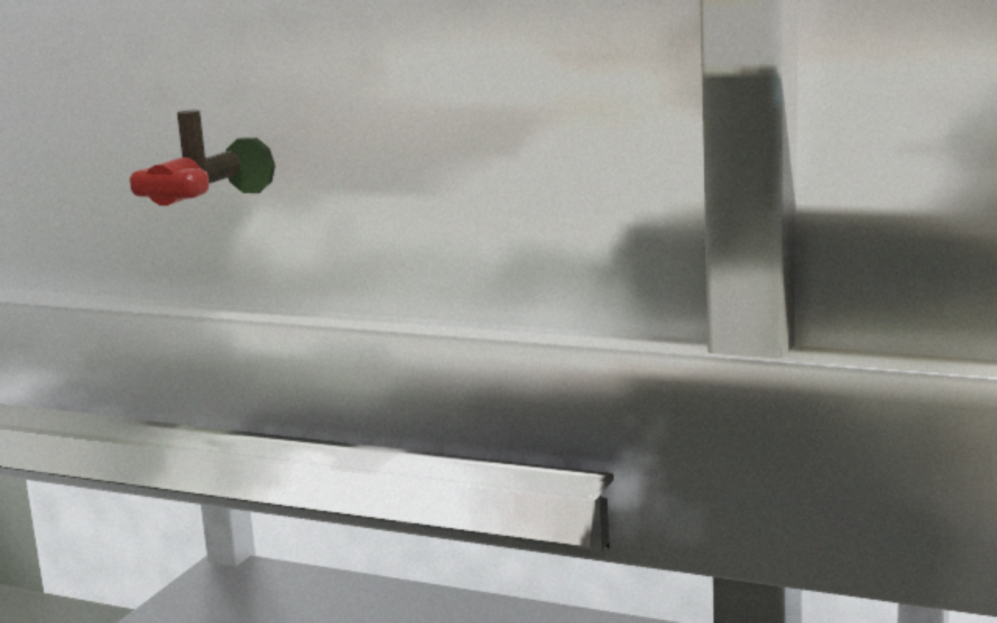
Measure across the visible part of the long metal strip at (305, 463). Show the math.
Real size: about 4.0 cm
Endpoints: (300, 509), (308, 439)
Size in pixels = sqrt((308 - 300)^2 + (509 - 439)^2) = 70 px
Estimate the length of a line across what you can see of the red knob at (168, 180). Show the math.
Real size: about 2.2 cm
Endpoints: (163, 162), (175, 203)
Size in pixels = sqrt((175 - 163)^2 + (203 - 162)^2) = 43 px
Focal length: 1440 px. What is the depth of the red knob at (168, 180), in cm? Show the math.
Distance from the camera = focal length * real size / size in pixels = 1440 * 2.2 / 43 = 73.7 cm
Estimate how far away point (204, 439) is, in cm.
80.6
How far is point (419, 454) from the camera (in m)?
0.765
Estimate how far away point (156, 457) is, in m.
0.808
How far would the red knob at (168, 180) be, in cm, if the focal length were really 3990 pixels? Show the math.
Distance from the camera = focal length * real size / size in pixels = 3990 * 2.2 / 43 = 204.1 cm
